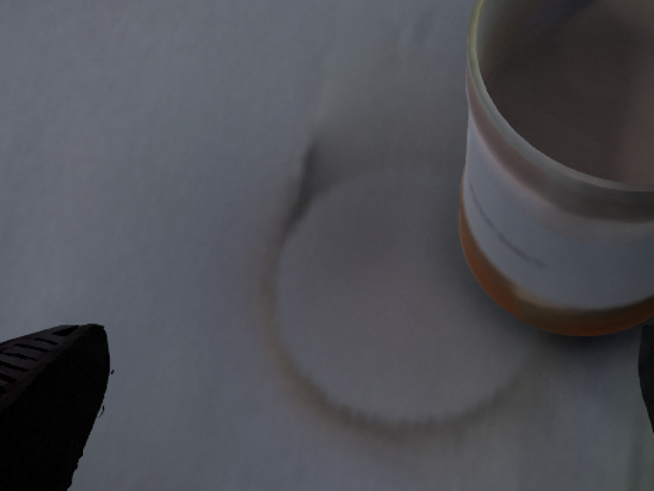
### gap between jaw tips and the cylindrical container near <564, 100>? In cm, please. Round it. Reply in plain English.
The straight-line distance between the gripper tips and the cylindrical container near <564, 100> is 8 cm.

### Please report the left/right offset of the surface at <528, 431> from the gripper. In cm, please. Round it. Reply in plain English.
For the fingers to line up with the surface at <528, 431>, the hand should shift 4 cm right.

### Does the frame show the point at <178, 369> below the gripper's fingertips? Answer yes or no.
Yes.

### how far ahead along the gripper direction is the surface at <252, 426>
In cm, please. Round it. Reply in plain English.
The forward distance from the fingertips along the tool axis to the surface at <252, 426> is 5 cm.

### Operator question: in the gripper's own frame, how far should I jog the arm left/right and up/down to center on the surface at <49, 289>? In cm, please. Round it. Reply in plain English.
The alignment correction needed for the surface at <49, 289> in the end effector's frame is 9 cm left and 4 cm down.

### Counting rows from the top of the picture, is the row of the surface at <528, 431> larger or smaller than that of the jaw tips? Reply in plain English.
The row number is larger for the surface at <528, 431>.

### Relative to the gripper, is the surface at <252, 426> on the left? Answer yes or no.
yes

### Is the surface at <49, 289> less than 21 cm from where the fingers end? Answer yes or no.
yes

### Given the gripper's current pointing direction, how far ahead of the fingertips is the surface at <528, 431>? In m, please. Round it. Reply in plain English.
For the fingertips to be even with the surface at <528, 431>, the arm must advance 0.05 m.

